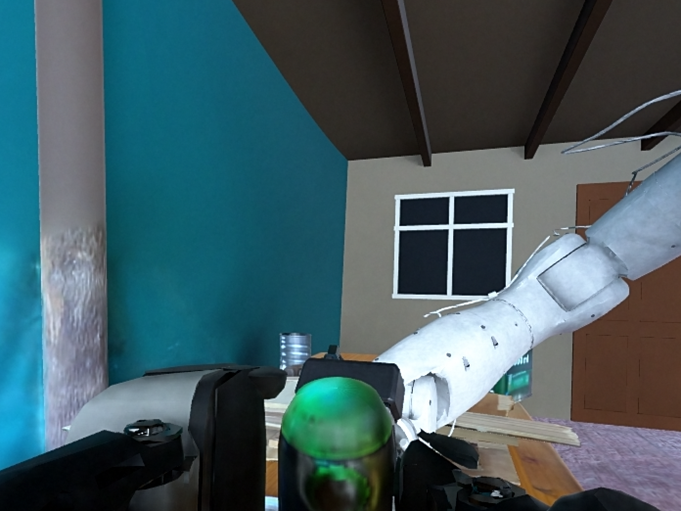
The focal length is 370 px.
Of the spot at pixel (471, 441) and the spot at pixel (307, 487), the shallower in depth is the spot at pixel (307, 487).
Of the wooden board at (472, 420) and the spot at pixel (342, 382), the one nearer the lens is the spot at pixel (342, 382).
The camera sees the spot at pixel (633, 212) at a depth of four hundred thirty millimetres.
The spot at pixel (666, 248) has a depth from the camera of four hundred fifteen millimetres.
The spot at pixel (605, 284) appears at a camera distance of four hundred sixty millimetres.
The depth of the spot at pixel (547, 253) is four hundred eighty-eight millimetres.
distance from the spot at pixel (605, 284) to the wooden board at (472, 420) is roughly two hundred eighty-nine millimetres
